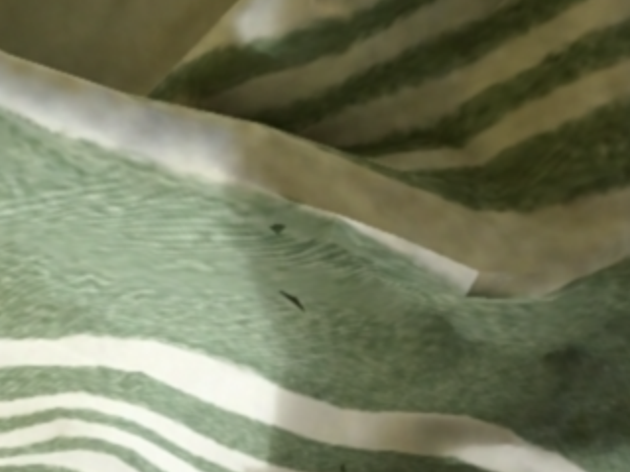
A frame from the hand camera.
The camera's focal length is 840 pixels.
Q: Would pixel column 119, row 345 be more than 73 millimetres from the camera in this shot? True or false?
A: True.
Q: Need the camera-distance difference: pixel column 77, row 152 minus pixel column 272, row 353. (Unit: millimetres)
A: Roughly -38 millimetres.
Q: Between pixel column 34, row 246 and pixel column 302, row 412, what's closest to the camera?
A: Pixel column 34, row 246.
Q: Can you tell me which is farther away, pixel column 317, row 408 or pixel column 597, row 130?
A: Pixel column 317, row 408.
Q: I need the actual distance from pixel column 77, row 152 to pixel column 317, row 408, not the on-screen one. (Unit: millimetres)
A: Roughly 73 millimetres.
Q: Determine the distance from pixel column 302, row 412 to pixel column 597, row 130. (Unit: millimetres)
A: Roughly 75 millimetres.
